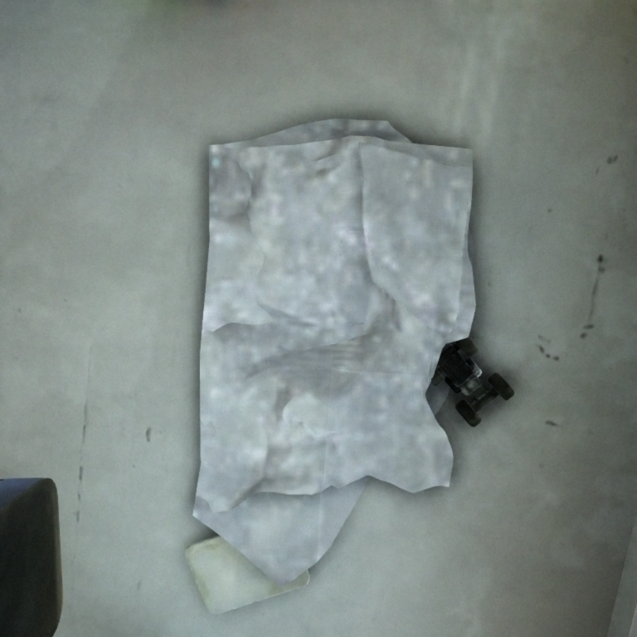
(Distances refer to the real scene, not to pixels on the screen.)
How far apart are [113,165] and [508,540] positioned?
0.807 feet

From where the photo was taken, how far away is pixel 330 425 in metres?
0.261

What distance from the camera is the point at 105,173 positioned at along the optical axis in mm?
259

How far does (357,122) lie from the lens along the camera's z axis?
9.84 inches

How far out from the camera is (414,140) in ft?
0.842

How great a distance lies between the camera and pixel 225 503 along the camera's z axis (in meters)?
0.276

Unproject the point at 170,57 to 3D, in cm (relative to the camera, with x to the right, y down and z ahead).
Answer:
(-6.1, -10.8, 25.1)

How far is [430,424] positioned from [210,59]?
0.179m

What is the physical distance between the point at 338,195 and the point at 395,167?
2.5 cm

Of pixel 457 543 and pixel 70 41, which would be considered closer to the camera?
pixel 70 41

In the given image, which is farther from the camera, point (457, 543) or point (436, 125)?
point (457, 543)

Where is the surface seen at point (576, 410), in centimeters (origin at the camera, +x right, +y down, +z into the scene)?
(11.7, 4.1, 27.5)

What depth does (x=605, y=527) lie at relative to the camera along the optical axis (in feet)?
0.932

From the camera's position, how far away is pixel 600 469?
27.9 centimetres

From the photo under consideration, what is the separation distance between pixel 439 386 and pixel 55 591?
21.0 cm

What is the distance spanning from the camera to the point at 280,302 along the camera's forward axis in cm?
26.1

